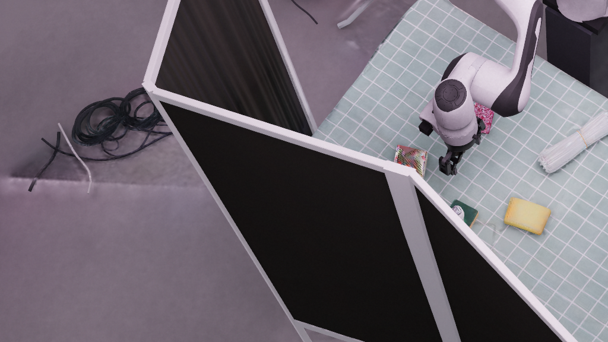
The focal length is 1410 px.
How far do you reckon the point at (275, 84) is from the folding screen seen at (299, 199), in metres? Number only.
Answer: 0.64
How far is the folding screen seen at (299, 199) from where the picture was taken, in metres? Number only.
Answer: 2.87
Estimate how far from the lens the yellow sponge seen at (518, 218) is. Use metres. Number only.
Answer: 3.41
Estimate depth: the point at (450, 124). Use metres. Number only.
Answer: 3.03
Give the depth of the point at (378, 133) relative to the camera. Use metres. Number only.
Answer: 3.59
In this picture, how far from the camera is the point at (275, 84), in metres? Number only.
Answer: 3.45
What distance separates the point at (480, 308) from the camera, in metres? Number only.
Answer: 2.83
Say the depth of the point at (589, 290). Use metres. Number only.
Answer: 3.33
